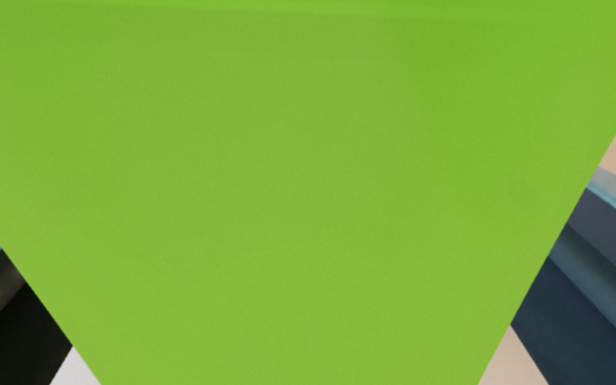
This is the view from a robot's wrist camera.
Q1. Pixel [585, 284] and pixel [41, 332]: distance? Give it in cm. Leave out the unit.
A1. 6.8

Q2. depth of pixel [600, 172]
Give it in cm. Leave out the unit.
A2. 8.2

Q3. Tell me how far into the scene pixel [32, 337] sits, measured from the camera. Give it in cm. Leave out the unit.
A3. 7.7

Q4. distance from camera to pixel [41, 332]? Give it in cm. Leave out the unit.
A4. 7.9

Q5. What's the camera depth reading for pixel [557, 296]? Give it in cm. Leave out the unit.
A5. 7.8

Q6. Depth reading at pixel [614, 368]? Give it in cm. Leave out the unit.
A6. 6.4

Q7. How far away from the viewer does pixel [552, 261] sit? Give it in cm. Leave out the unit.
A7. 8.3

Q8. At what distance from the camera does pixel [585, 284] appear? Give it in cm. Leave out the unit.
A8. 6.9

